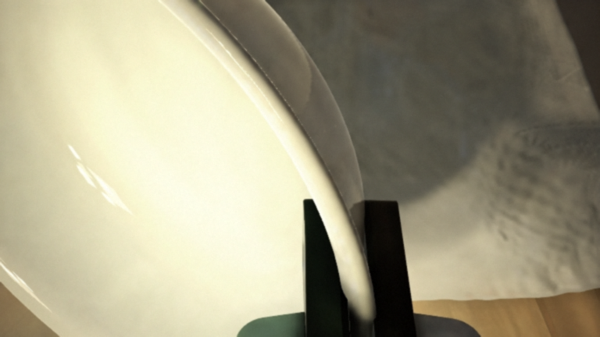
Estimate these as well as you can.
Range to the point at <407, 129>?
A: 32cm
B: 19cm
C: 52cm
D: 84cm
B
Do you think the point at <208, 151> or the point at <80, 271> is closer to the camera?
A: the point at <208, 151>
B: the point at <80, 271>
A
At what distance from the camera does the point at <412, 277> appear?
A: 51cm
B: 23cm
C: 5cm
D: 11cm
B
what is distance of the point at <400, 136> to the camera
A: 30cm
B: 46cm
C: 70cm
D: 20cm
D
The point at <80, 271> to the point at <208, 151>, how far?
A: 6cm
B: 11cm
A
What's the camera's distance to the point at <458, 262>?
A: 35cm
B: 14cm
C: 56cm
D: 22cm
D
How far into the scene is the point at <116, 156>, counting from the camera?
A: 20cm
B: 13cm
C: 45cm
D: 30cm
A
